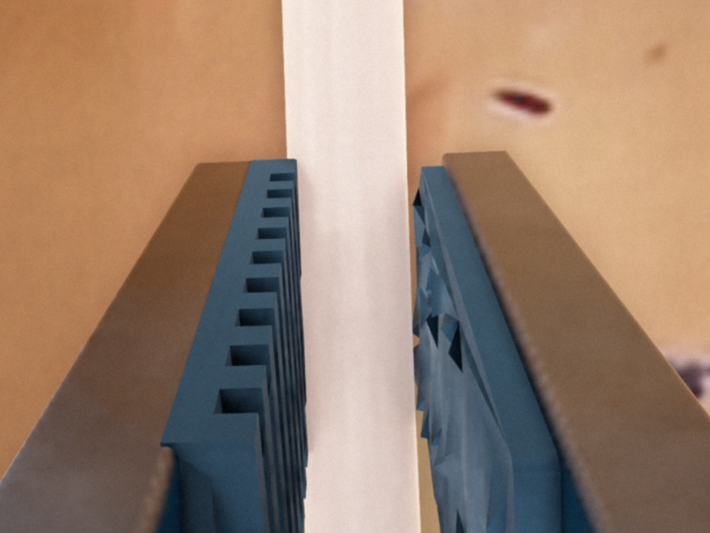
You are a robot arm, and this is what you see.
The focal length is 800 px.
### The spot at pixel 353,330: less than 0.05 m from camera? (yes/no)
No.

### Do you think the spot at pixel 319,144 or the spot at pixel 693,225 is closer to the camera? Reply in plain English.
The closer one is the spot at pixel 319,144.

### How far does the spot at pixel 78,341 lie from the point of view of this shot? Reply in plain English.
Roughly 0.113 m.

